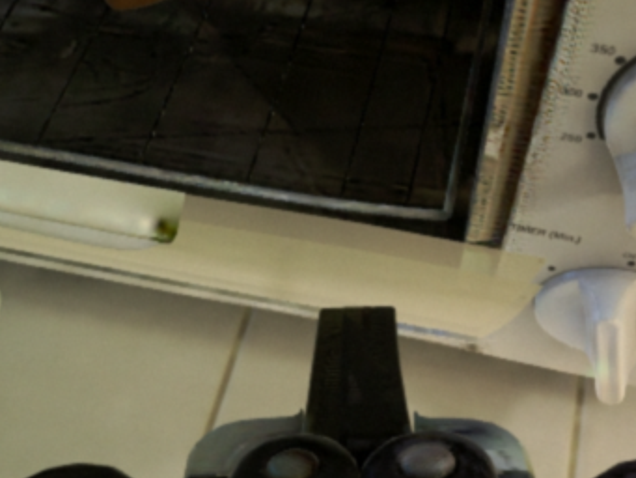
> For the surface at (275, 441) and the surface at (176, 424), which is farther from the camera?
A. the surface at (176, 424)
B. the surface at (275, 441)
A
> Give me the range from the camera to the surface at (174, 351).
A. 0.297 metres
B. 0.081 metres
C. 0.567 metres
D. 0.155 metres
A
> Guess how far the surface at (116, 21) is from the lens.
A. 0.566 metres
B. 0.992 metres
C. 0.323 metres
C
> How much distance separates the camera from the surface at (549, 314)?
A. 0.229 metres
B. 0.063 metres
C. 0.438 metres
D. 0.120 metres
A
